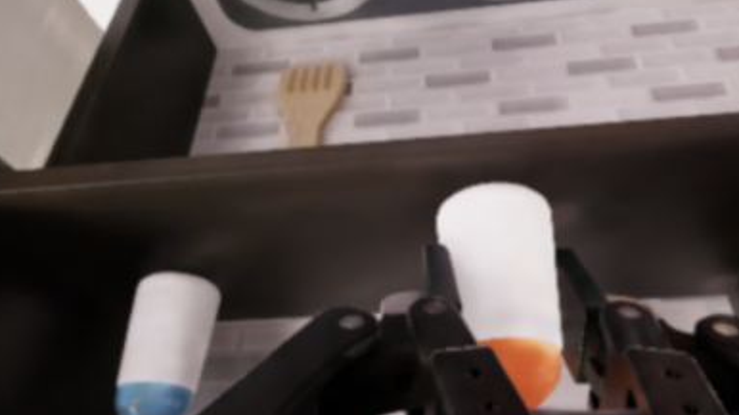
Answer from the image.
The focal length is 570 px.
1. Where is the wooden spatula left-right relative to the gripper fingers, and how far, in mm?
left by 78
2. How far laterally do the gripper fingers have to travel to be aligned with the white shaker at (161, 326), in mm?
left by 124
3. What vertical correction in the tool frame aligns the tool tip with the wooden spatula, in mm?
up by 26
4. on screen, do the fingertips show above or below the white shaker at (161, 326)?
above
